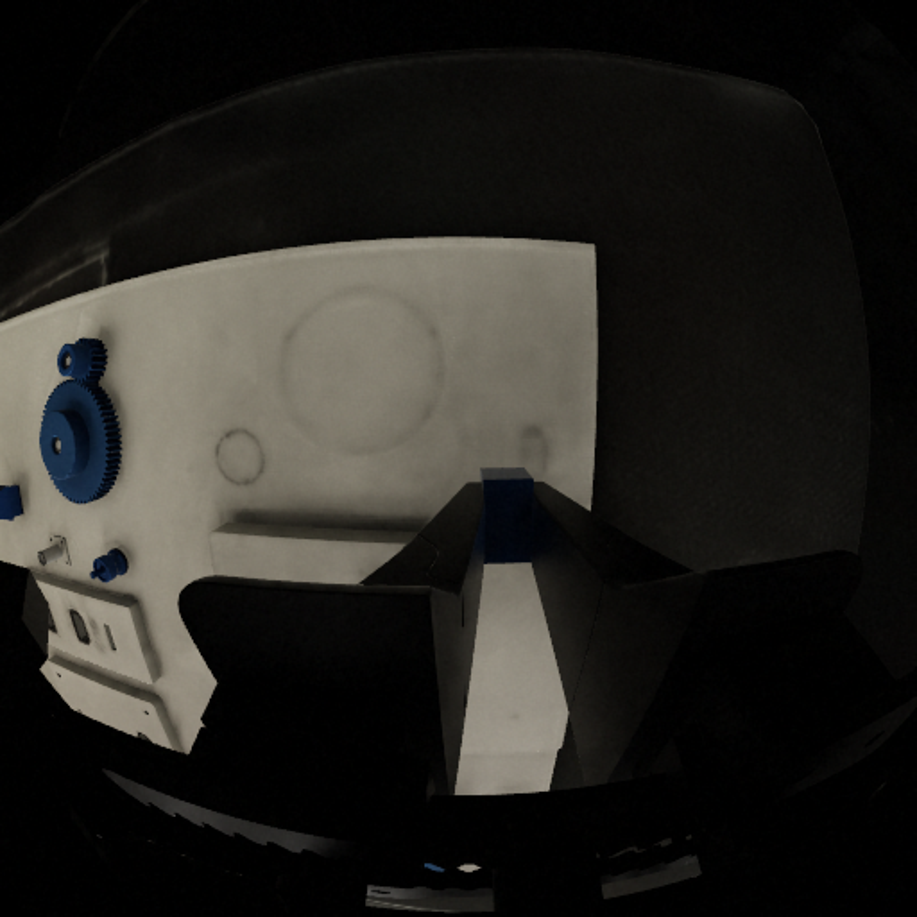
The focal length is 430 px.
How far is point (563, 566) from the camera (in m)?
0.08
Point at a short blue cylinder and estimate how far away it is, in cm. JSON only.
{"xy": [113, 557], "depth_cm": 16.4}
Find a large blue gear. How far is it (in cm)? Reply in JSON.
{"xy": [83, 434], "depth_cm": 14.8}
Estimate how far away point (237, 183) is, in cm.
14.9
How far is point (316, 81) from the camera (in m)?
0.14
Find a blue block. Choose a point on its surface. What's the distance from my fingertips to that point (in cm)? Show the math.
Where the fingertips would meet: pixel (499, 500), depth ≈ 11.2 cm
Blue block: pixel (514, 539), depth ≈ 10.2 cm
Forward = object depth − fingertip depth = 10.2 − 11.2 = -1.0 cm
Right of the fingertips ≈ 0.3 cm
Down from the fingertips ≈ 0.8 cm
Distance = √(forward² + right² + down²) = √((-1.0)² + 0.3² + 0.8²) = 1.3 cm
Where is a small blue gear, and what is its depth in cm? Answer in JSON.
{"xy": [90, 357], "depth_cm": 14.6}
